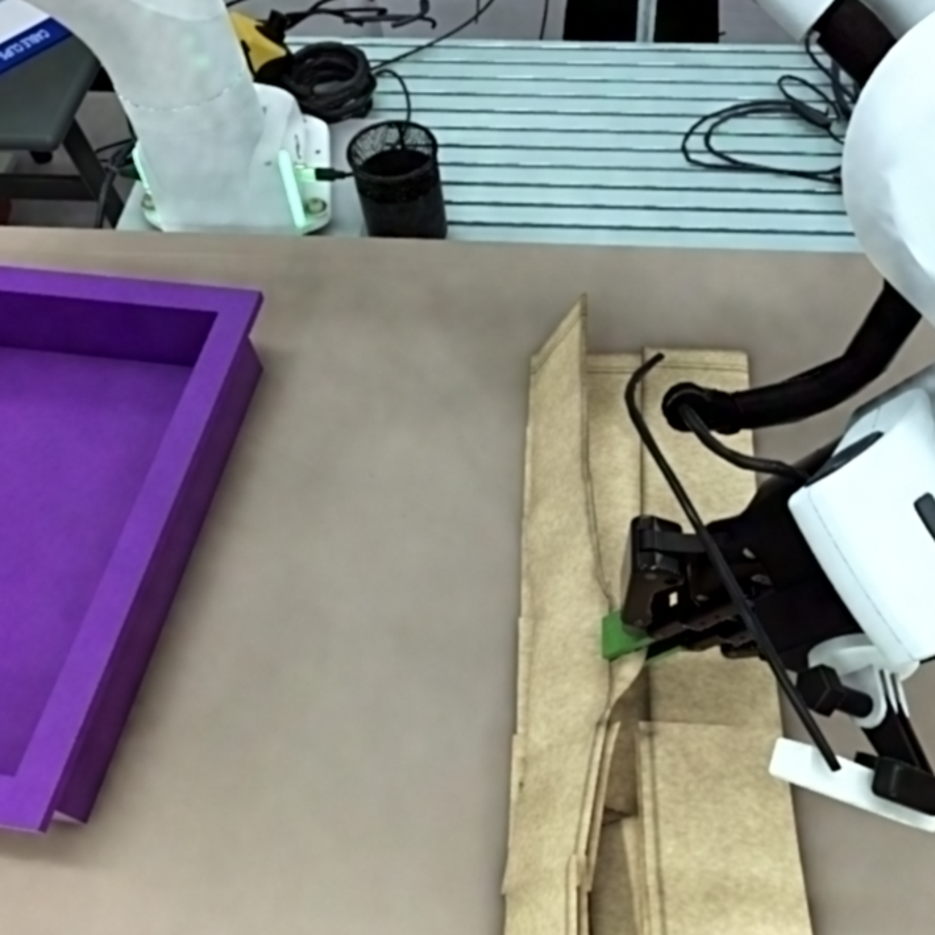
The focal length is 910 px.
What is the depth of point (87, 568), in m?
0.57
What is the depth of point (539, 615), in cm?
54.0
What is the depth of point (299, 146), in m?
0.92
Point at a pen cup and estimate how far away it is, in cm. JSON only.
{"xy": [387, 170], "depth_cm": 89.8}
